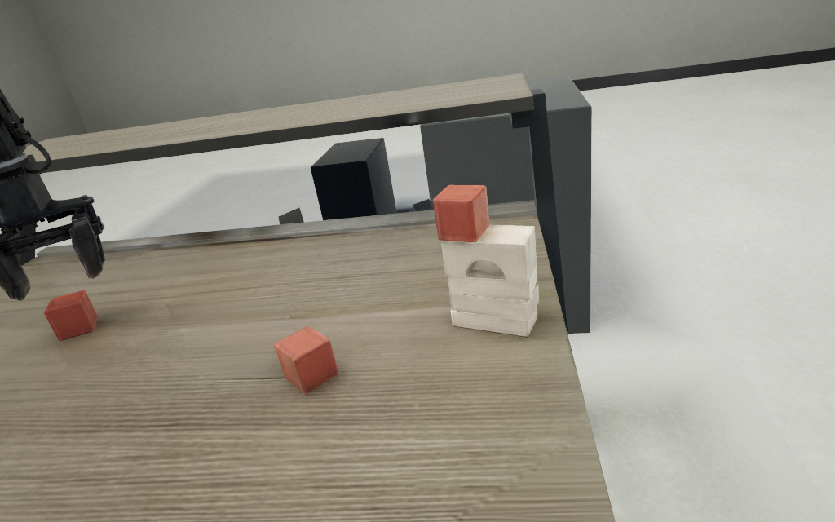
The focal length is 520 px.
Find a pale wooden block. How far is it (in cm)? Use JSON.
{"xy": [525, 328], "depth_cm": 37.6}
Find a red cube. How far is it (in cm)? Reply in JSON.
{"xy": [60, 316], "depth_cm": 46.7}
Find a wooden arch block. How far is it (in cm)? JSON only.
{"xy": [508, 246], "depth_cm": 34.9}
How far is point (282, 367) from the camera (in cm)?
37.0
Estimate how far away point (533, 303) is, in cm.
37.9
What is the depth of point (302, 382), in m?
0.35
